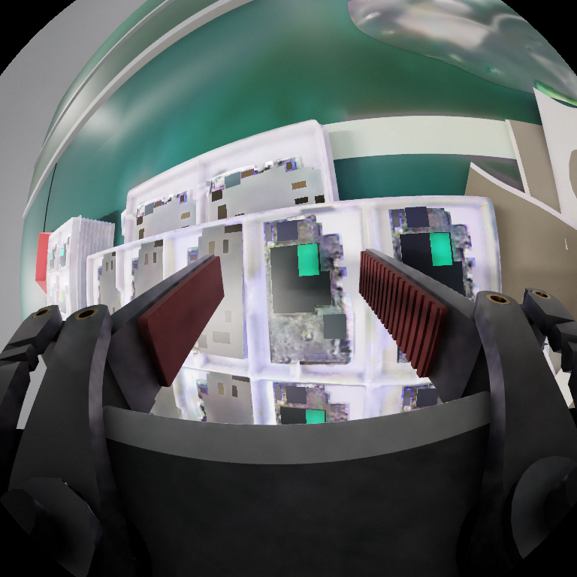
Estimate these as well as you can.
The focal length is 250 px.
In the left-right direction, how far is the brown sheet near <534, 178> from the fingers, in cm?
Right: 20 cm.
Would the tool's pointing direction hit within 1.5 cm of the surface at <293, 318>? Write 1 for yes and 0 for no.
0
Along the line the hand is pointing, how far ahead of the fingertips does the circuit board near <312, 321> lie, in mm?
14 mm.
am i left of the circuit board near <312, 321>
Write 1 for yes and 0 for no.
1
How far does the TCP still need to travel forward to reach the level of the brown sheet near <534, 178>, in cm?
2 cm.
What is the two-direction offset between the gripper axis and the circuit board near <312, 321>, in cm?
Right: 1 cm and down: 4 cm.
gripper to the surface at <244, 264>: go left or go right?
Left.
